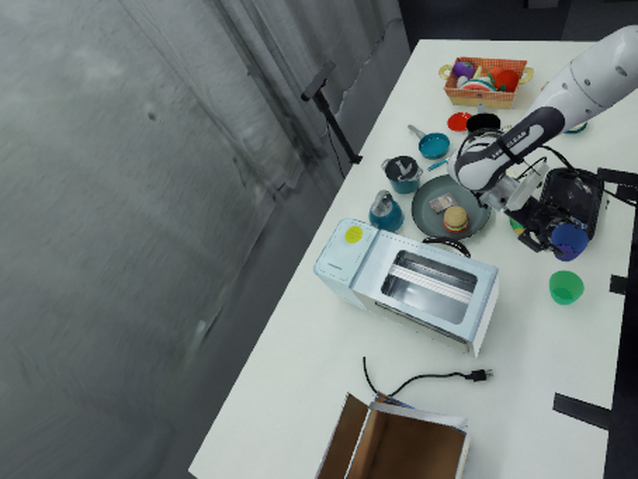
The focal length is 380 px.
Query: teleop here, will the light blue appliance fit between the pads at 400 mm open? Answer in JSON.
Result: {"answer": true}
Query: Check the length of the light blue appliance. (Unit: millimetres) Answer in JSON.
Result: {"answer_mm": 454}
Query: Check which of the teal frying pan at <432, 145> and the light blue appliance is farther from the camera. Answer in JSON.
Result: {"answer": "teal frying pan"}
